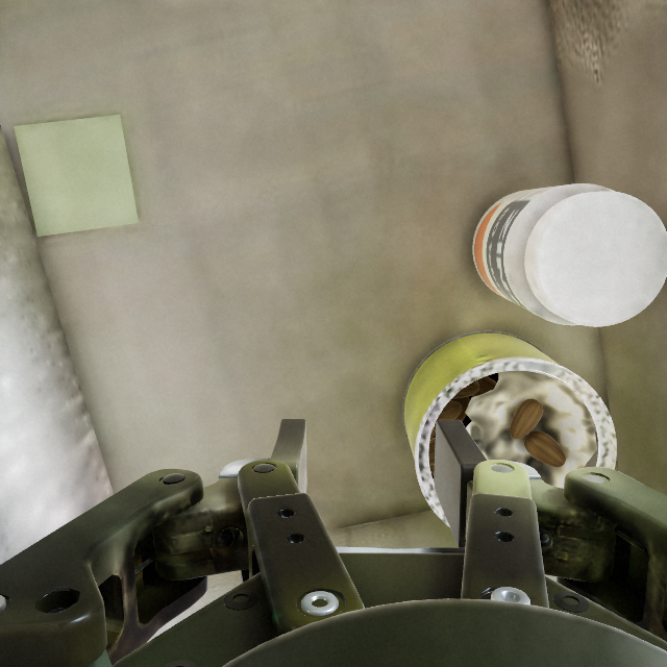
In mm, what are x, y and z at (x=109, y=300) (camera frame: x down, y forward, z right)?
(-16, 320, -112)

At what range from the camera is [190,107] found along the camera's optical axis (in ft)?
0.99

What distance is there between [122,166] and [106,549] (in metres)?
0.24

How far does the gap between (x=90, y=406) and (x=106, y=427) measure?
0.045 ft

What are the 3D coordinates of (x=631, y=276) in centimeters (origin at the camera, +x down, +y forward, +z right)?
(-2.0, 21.9, 10.2)

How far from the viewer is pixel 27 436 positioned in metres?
0.27

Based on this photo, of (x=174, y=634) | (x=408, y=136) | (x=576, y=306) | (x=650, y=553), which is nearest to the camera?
(x=174, y=634)

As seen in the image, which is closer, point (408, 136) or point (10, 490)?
point (10, 490)

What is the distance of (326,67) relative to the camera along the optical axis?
0.30m

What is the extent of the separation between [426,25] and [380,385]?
0.565ft

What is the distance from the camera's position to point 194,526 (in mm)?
132

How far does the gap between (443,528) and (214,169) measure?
0.21 metres

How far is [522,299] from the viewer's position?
24.3 cm

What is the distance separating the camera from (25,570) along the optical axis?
0.329ft

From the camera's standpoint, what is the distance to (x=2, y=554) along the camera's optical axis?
241 millimetres

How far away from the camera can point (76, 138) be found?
30.3cm

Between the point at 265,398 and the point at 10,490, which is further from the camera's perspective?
the point at 265,398
